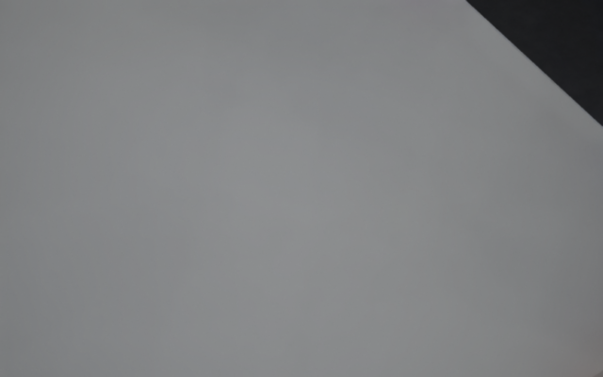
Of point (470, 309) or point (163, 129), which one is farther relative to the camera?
point (163, 129)

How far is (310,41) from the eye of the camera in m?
0.490

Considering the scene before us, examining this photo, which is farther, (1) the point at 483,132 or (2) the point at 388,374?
(1) the point at 483,132

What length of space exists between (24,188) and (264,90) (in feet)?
0.207

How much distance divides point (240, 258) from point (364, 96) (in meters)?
0.059

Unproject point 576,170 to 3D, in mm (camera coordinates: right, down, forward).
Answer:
(63, -4, 457)

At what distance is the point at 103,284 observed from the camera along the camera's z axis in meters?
0.436

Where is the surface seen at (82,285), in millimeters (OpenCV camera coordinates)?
(-48, 21, 436)

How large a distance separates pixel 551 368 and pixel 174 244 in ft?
0.291

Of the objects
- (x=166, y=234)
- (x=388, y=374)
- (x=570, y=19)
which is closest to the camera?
(x=388, y=374)

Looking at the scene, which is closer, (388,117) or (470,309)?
(470,309)

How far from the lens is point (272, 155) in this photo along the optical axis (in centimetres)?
46.3

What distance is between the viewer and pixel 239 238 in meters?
0.445

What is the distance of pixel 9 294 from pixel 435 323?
0.093m

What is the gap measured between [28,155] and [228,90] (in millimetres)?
51

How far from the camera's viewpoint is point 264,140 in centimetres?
46.7

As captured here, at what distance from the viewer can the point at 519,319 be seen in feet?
1.394

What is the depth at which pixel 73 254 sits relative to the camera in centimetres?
44.2

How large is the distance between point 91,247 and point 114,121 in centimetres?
4.1

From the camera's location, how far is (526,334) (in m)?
0.422

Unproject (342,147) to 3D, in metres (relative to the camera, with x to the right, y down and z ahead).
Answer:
(0.010, -0.010, 0.464)

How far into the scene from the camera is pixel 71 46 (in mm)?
493

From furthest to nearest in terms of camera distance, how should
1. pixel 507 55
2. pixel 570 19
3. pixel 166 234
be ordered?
pixel 570 19 → pixel 507 55 → pixel 166 234
